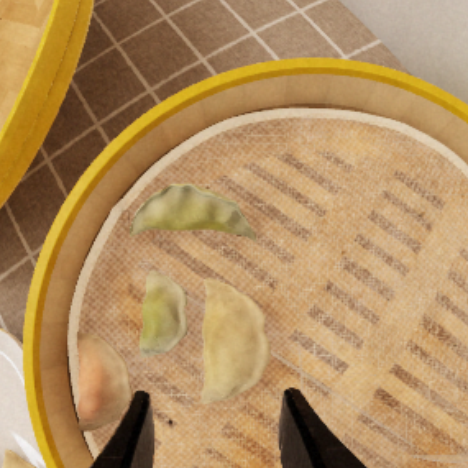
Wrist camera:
**Question:** Is the width of the pale yellow dumpling @ (224, 360) above 10 millimetres? Return a boolean.
**Answer:** True

**Question:** Actual length of the pale yellow dumpling @ (224, 360), please.
**Answer:** Maybe 47 millimetres.

